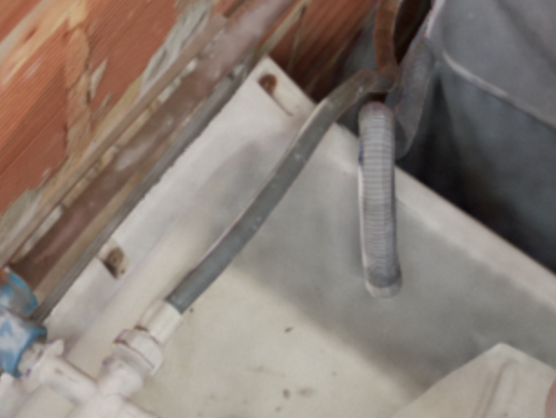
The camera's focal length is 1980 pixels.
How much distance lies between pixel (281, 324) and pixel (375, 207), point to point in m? 0.3
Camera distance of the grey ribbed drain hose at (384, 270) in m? 1.4
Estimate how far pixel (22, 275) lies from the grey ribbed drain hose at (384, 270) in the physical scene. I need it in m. 0.3
